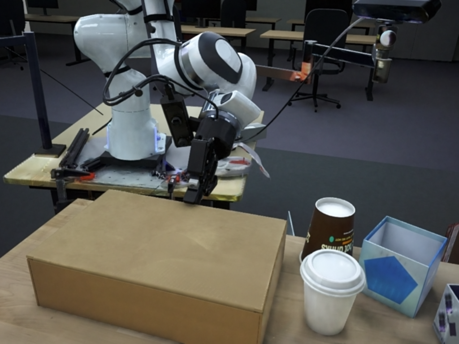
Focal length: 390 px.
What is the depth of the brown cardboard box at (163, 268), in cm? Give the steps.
Real span ≈ 32.9 cm
Edge pixels: (36, 246), (276, 289)
Span in pixels = √((276 - 36)² + (289 - 246)²) = 244 px
Distance = focal length · real span / span in pixels = 390 · 32.9 / 244 = 52.6 cm
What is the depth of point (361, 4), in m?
0.709
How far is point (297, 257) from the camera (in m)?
0.670
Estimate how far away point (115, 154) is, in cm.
113.2
